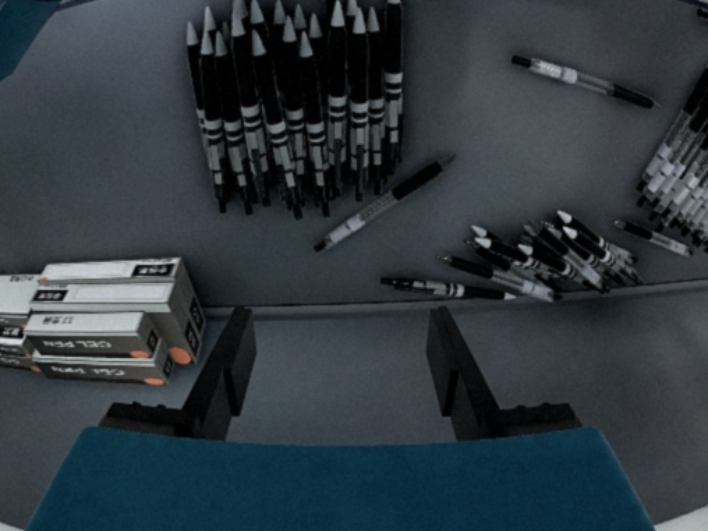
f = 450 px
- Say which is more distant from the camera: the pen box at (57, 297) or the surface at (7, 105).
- the pen box at (57, 297)
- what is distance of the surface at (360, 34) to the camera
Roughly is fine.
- about 24 cm
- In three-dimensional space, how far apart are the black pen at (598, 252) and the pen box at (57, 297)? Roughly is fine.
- about 50 cm
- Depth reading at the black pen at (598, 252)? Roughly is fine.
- about 36 cm
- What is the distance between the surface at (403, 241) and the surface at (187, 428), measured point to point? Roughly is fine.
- about 30 cm
